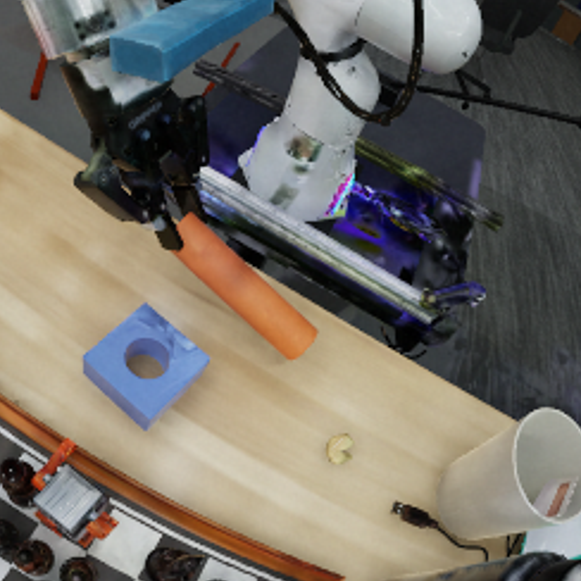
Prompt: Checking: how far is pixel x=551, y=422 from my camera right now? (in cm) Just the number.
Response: 40.3

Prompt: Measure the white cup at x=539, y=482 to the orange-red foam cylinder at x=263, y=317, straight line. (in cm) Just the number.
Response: 30.9

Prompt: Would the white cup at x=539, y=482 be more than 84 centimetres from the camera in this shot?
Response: no

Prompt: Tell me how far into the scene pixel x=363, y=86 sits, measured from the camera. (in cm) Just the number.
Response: 56.7

